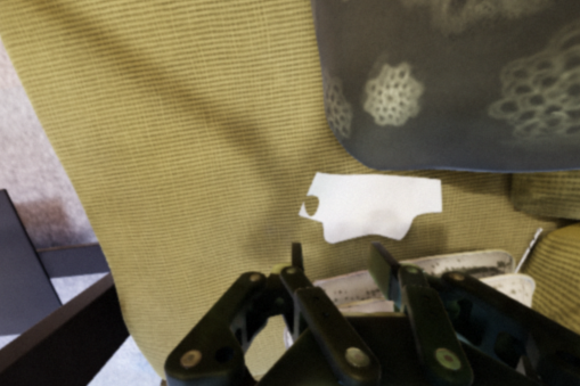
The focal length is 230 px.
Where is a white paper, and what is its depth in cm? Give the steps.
Position in the image: (366, 214)
Opposite edges: (369, 234), (371, 174)
Size in the image = √((371 - 369)² + (234 - 174)²) = 60 px
Physical size ≈ 8.3 cm
Distance from the camera = focal length · physical size / size in the image = 230 · 8.3 / 60 = 31.8 cm
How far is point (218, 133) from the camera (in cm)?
28.4
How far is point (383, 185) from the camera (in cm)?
30.6
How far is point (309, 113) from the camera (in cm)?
28.3
